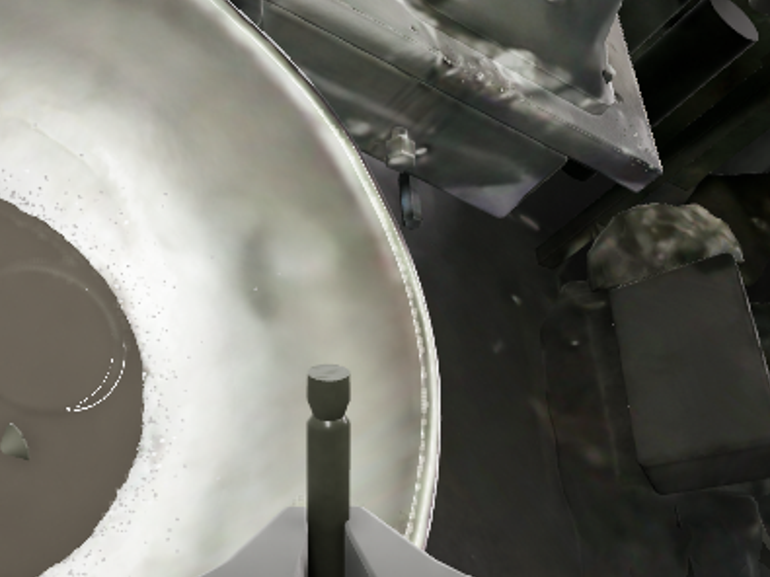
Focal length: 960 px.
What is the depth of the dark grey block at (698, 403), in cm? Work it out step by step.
Real size ≈ 36.7 cm
Edges: (661, 273), (722, 485)
Apparent size = √((722 - 661)² + (485 - 273)²) = 221 px
Distance from the camera = focal length × real size / apparent size = 960 × 36.7 / 221 = 159.4 cm
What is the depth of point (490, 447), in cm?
172.1
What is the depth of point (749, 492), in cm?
167.1
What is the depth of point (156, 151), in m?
0.398
